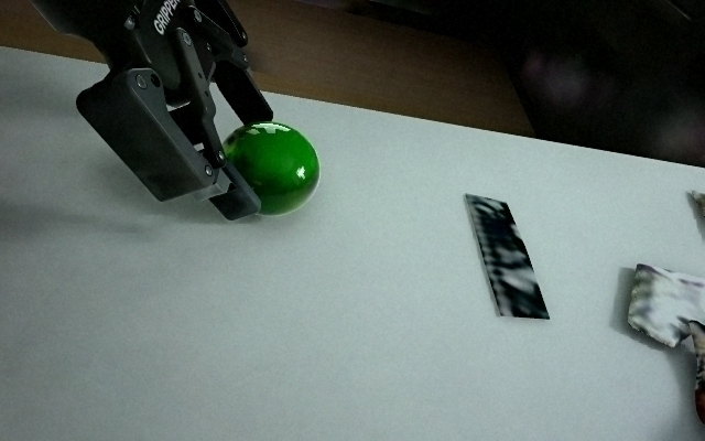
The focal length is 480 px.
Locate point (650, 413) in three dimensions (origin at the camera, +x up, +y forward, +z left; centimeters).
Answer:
(-11.6, 28.7, -17.9)

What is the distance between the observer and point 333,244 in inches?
12.32

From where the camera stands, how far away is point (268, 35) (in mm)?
1945

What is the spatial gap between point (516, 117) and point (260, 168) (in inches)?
76.11

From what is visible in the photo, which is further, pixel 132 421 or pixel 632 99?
pixel 632 99

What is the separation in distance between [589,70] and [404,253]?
1564 mm

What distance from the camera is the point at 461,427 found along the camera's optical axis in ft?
0.82

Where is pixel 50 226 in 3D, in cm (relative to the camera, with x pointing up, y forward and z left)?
(-0.3, 26.9, 17.0)

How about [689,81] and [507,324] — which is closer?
[507,324]

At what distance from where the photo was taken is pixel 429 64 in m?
2.14

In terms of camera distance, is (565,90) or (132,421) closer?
(132,421)

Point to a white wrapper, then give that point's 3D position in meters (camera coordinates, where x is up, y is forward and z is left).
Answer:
(668, 309), at (-0.063, 0.341, -0.226)

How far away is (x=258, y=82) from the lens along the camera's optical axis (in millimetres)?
1708

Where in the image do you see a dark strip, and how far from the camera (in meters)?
[519,278], 0.332 meters

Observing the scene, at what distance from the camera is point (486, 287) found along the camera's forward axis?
12.67 inches

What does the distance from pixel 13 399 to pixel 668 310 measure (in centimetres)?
39.6

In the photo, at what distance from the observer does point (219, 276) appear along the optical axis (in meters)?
0.28

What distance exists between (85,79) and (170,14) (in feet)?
0.55

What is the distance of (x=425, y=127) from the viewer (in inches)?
17.08
